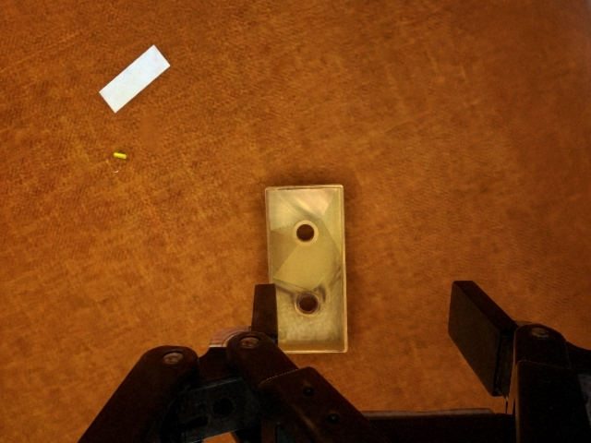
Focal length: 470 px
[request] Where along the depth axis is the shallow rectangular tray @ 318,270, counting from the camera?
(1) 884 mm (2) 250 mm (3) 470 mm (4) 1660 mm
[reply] (2)
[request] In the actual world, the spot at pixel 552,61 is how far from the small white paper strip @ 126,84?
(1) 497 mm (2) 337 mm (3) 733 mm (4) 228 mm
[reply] (4)
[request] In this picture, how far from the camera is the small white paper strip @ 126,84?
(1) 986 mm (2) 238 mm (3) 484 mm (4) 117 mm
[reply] (2)
